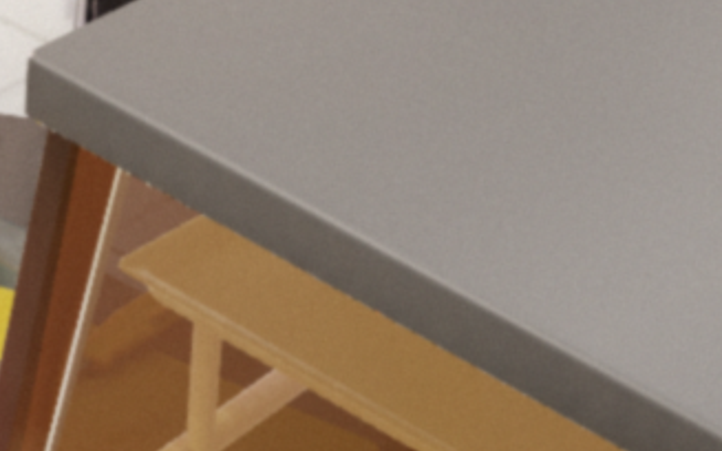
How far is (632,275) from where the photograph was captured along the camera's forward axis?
2129mm

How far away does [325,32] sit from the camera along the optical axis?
2.31 m

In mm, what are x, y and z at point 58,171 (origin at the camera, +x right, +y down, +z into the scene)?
(-172, -31, 2305)

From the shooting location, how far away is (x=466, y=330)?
210.9 centimetres

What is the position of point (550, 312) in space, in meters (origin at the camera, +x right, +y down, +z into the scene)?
(0.098, 0.045, 2.093)

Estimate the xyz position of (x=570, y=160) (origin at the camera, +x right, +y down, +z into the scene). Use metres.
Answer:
(0.114, -0.036, 2.218)

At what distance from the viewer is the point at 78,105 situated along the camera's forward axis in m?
2.24

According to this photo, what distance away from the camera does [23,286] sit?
2341 millimetres

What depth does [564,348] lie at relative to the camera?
2.07 m

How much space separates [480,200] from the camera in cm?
217.6

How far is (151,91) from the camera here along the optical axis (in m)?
2.23

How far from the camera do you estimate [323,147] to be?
2.21 metres
